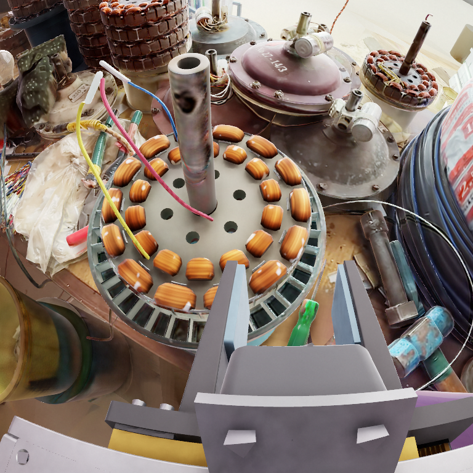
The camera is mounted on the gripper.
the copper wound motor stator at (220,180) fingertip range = 8.3 centimeters.
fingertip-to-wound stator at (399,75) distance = 40.9 centimeters.
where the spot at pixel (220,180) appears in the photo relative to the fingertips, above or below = Above.
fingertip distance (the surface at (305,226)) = 5.2 centimeters.
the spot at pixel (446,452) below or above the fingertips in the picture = Below.
